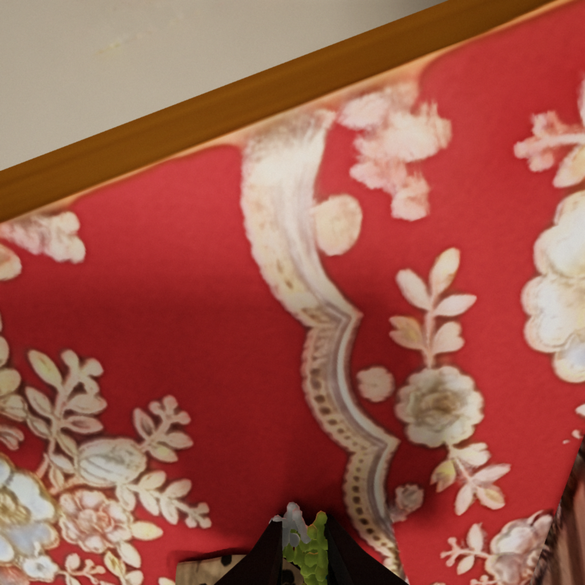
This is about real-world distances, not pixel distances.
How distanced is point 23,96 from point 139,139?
1.12 meters

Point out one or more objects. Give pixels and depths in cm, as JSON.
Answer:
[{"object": "multicolour knobbly bracelet", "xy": [306, 544], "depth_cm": 10.0}]

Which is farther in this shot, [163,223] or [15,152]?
[15,152]

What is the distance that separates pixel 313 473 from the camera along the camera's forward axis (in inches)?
4.30

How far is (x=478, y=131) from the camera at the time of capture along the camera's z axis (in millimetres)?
83

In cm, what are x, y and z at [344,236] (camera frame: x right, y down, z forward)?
(1.6, -1.8, 8.9)

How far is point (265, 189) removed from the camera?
86mm

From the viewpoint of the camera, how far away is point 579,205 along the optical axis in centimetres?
8.7

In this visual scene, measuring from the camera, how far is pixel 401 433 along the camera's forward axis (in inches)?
4.15

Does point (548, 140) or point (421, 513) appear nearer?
point (548, 140)

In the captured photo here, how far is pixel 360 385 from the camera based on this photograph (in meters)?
0.10

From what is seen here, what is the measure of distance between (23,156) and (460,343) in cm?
118.5

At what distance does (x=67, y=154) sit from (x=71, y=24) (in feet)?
3.55

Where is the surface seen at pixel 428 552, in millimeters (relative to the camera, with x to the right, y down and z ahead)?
(56, 108, 118)

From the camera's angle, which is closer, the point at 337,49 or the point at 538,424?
the point at 337,49

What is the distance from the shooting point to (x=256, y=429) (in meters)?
0.10

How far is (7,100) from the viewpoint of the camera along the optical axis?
793mm

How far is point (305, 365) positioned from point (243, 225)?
5.2 cm
